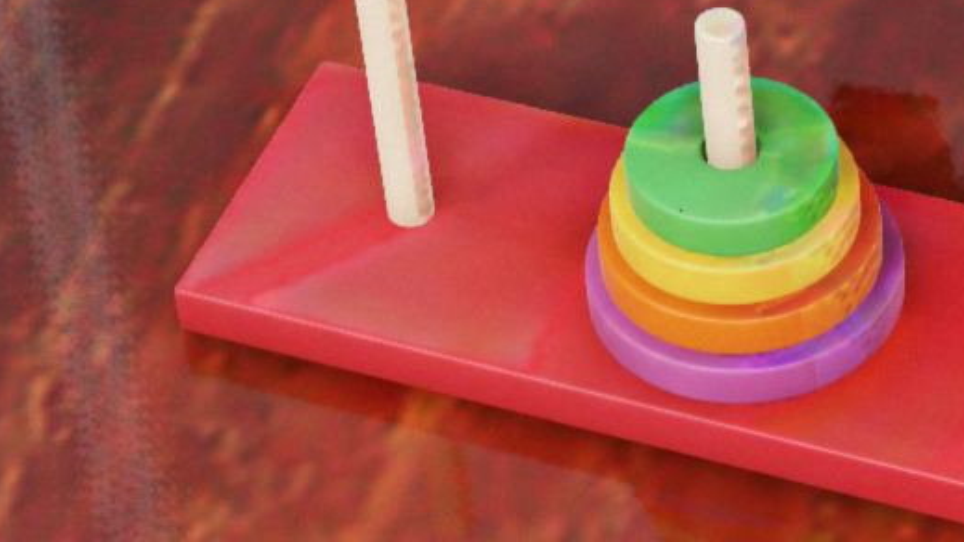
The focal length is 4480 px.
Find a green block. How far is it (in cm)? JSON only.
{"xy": [669, 175], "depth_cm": 70.6}
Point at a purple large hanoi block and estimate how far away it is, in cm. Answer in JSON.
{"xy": [658, 364], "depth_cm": 71.3}
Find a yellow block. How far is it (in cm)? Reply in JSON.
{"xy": [697, 275], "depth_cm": 70.3}
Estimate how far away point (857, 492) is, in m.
0.709
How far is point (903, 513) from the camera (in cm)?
70.8
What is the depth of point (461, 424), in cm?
73.0
